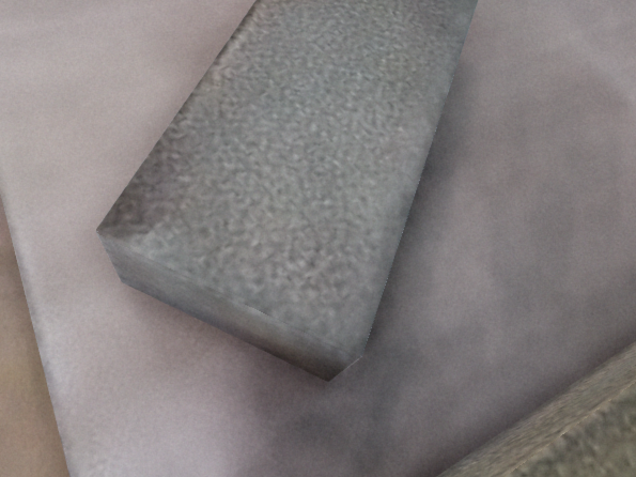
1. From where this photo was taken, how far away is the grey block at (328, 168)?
4.0 inches
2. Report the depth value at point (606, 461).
3.3 inches
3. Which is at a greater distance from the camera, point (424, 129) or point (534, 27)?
point (534, 27)
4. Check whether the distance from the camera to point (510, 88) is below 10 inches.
yes
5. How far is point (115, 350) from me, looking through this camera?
4.0 inches
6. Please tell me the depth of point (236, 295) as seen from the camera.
3.3 inches
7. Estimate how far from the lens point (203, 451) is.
3.8 inches
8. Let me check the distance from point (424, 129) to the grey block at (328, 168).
1.1 inches
